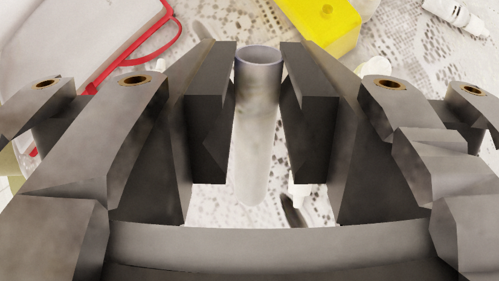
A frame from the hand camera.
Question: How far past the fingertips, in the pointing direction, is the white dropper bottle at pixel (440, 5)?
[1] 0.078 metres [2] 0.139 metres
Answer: [2] 0.139 metres

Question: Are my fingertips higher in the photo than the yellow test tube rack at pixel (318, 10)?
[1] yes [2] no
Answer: [2] no

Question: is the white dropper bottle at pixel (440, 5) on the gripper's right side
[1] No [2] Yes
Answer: [2] Yes

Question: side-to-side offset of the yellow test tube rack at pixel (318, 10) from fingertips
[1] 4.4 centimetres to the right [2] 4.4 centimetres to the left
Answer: [1] 4.4 centimetres to the right

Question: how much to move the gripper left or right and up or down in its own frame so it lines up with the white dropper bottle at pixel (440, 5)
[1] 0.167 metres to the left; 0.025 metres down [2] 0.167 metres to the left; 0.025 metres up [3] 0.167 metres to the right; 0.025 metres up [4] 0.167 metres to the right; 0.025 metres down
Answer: [3] 0.167 metres to the right; 0.025 metres up

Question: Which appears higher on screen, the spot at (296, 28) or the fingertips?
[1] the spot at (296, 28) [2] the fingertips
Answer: [1] the spot at (296, 28)

